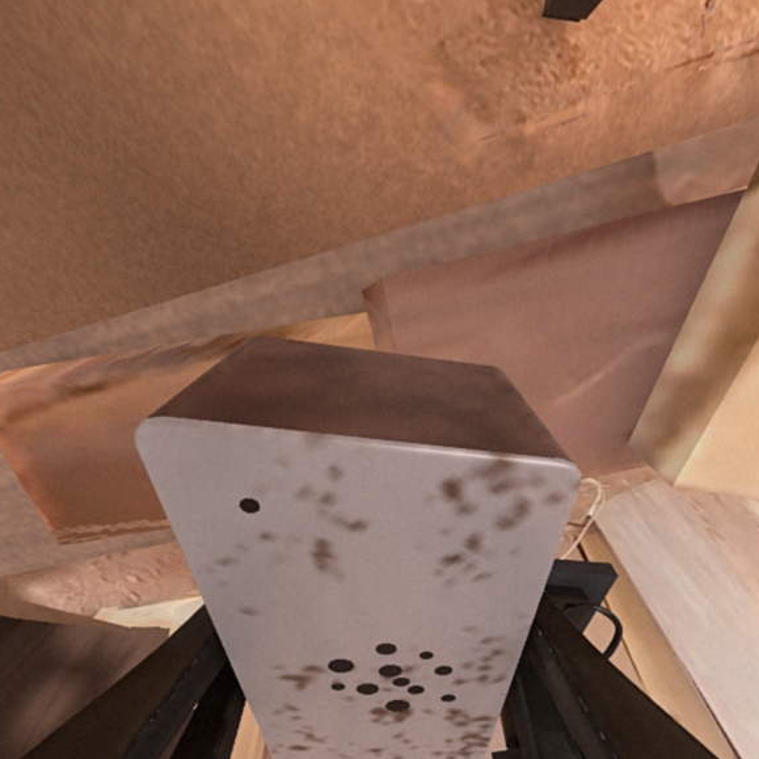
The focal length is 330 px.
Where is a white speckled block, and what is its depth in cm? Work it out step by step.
Pixel: (336, 586)
Edge pixels: (178, 543), (543, 591)
Span in the image = √((543 − 178)² + (591 − 543)²) = 368 px
True span ≈ 6.2 cm
Distance from the camera = focal length × true span / span in the image = 330 × 6.2 / 368 = 5.6 cm
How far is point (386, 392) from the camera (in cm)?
5.7
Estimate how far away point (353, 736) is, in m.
0.085
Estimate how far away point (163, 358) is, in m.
0.185
